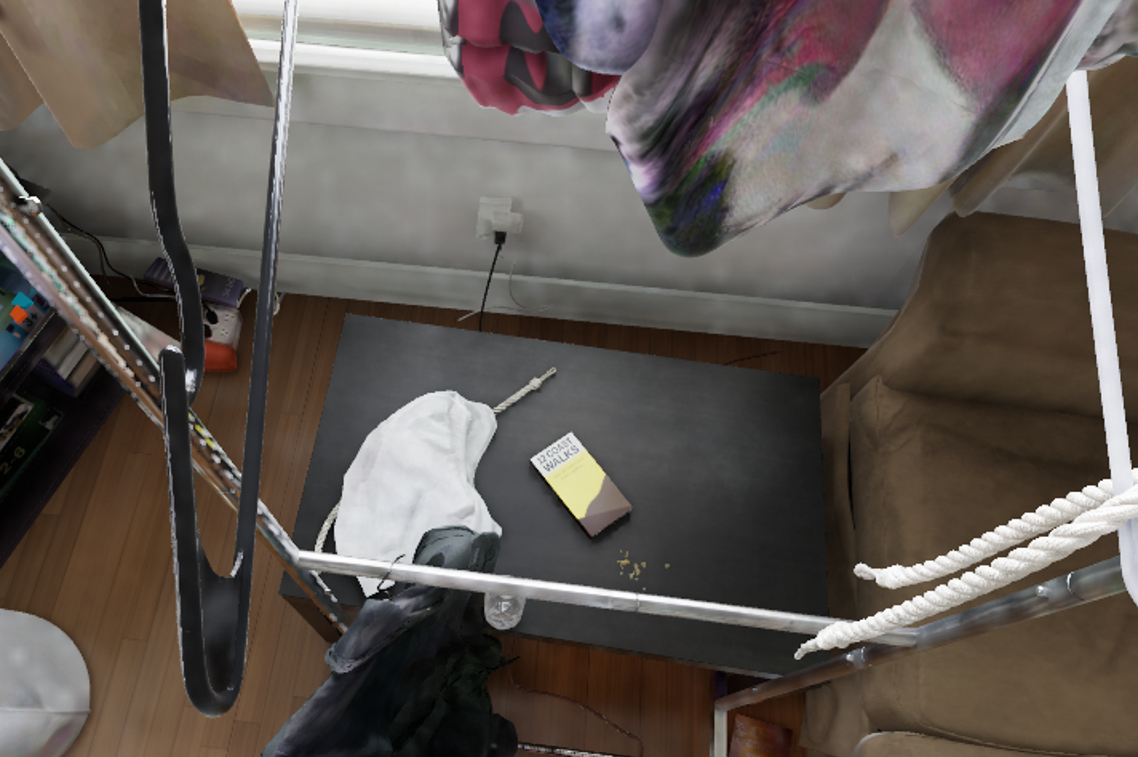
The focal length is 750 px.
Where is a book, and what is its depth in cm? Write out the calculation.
Location: (595, 515)
Edges: (550, 446), (611, 524)
Apparent size = sqrt((611 - 550)^2 + (524 - 446)^2) = 99 px
Actual size: about 17.5 cm
Distance from the camera = focal length * actual size / apparent size = 750 * 17.5 / 99 = 132.6 cm
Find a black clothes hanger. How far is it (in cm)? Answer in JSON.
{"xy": [181, 374], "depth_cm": 20.4}
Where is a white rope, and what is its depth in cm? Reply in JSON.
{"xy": [1106, 510], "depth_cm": 31.3}
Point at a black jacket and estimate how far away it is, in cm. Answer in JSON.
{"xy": [413, 709], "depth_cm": 141.0}
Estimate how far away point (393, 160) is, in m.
1.563
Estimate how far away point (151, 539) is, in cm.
174.2
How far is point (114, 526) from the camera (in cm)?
175.3
